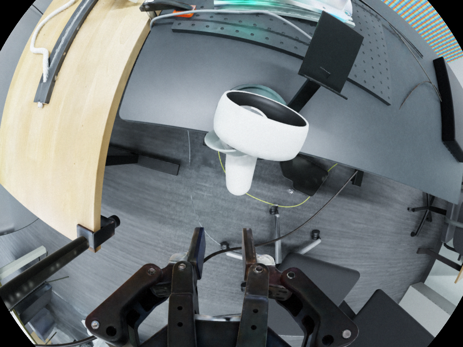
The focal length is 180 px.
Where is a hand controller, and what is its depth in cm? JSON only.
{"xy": [242, 114], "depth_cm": 12.0}
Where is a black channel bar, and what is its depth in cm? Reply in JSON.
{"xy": [48, 87], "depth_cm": 22.4}
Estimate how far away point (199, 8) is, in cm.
22.5
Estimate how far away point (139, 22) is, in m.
0.239
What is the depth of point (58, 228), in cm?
26.8
